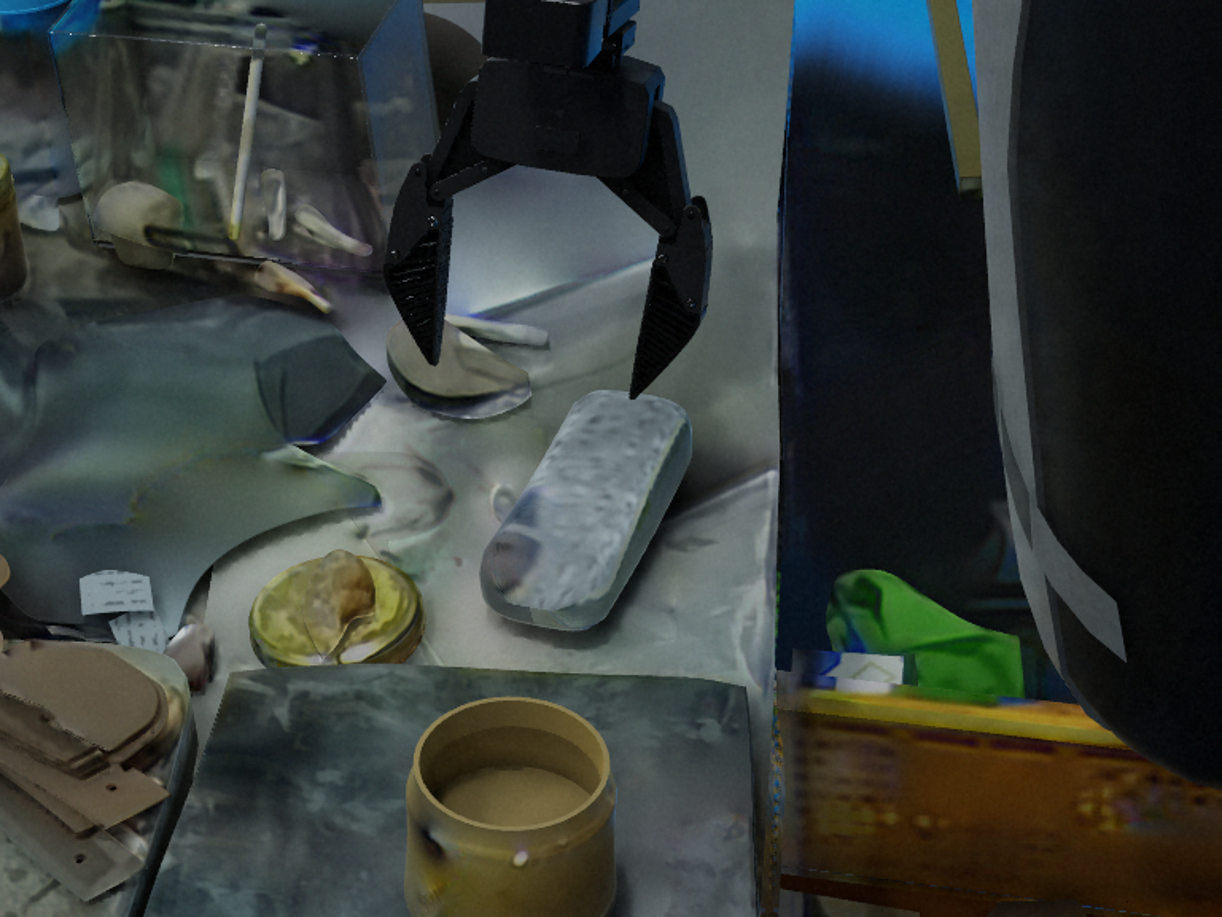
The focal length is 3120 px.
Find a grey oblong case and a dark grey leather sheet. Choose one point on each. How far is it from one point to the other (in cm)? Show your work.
Grey oblong case: at (619, 491), depth ≈ 148.3 cm
Dark grey leather sheet: at (215, 467), depth ≈ 156.3 cm
Difference across the image ≈ 19.8 cm
Depth difference = 156.3 - 148.3 = 8.0 cm
Straight-line distance = √(difference across the image² + depth difference²) = √(19.8² + 8.0²) = 21.4 cm
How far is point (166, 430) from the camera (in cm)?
158.4
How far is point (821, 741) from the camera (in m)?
2.070
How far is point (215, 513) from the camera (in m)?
1.540
